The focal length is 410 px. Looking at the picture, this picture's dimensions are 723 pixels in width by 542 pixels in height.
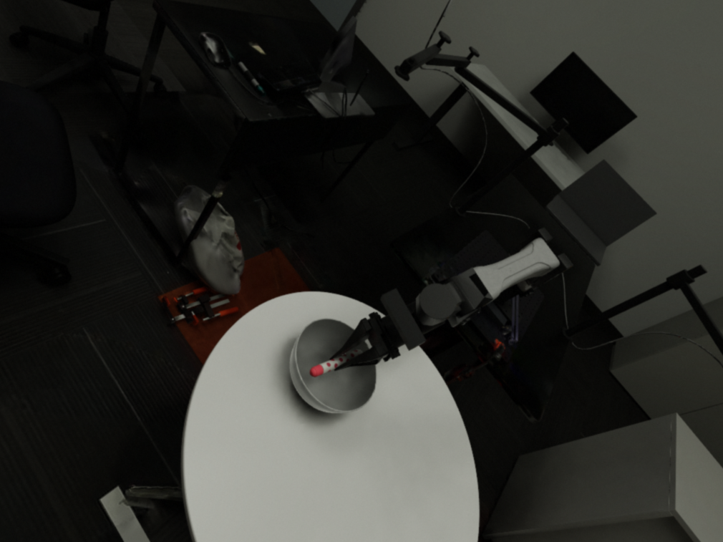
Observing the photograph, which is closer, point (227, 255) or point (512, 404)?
point (227, 255)

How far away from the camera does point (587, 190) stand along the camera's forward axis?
6.011ft

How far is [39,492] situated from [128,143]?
43.96 inches

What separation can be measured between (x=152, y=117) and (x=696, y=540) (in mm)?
2510

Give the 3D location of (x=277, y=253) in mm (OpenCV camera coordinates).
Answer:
(-395, -82, 1861)

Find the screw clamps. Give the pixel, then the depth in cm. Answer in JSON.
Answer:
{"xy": [192, 317], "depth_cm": 143.7}

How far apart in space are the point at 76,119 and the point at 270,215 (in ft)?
2.936

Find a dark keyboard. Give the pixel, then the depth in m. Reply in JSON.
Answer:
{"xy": [277, 84], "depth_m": 1.148}

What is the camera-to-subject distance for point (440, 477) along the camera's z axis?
0.819 metres

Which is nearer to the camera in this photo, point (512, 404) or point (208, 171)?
point (208, 171)

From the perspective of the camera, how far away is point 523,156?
126.5 cm

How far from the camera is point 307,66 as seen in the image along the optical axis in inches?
51.97

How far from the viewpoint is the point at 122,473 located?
1115 millimetres

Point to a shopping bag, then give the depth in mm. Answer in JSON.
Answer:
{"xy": [220, 253], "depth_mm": 1490}

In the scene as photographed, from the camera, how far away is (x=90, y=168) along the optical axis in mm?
1522

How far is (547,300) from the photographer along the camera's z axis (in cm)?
148.0

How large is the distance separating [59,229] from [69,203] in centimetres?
48.5

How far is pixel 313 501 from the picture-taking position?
648 millimetres

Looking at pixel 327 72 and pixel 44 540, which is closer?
pixel 44 540

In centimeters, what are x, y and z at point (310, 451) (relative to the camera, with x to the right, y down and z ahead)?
(-8.7, 29.7, 68.6)
